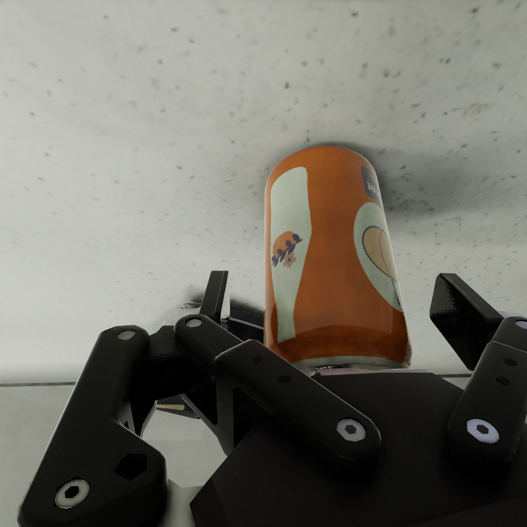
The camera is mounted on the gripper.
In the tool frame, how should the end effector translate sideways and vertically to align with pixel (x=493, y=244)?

right 12.0 cm, down 1.2 cm

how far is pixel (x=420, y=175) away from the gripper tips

~7.7 cm

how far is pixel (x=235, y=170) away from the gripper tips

~7.1 cm

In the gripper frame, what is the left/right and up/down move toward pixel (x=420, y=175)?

right 5.2 cm, up 3.8 cm

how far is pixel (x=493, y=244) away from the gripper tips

~14.1 cm

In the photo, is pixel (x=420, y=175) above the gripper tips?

yes

